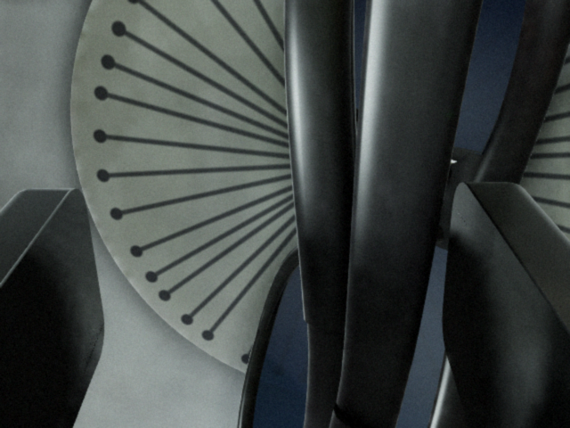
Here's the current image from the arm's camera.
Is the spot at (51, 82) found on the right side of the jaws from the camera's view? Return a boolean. False
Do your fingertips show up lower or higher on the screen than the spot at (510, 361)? Higher
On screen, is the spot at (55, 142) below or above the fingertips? Above
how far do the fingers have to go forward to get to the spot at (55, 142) 5.6 centimetres
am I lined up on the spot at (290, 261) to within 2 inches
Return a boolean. True
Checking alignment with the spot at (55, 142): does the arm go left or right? Left
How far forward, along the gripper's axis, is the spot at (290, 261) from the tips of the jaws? 3.4 centimetres
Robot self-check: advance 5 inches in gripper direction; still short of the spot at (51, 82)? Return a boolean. False
